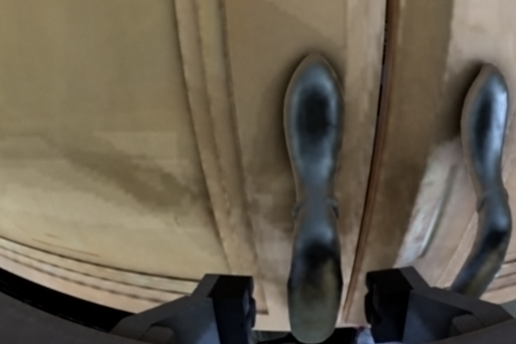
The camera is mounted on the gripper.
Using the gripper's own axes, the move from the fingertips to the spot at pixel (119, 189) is 8 cm to the left, 3 cm up and 2 cm forward.
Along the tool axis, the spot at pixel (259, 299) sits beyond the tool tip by 4 cm.
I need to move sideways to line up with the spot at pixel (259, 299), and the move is 2 cm to the left.
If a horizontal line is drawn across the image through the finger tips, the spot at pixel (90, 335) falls below it.
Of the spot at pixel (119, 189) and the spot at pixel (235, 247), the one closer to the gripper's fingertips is the spot at pixel (235, 247).
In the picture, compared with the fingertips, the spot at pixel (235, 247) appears higher.
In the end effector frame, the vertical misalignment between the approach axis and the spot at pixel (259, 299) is 3 cm down.
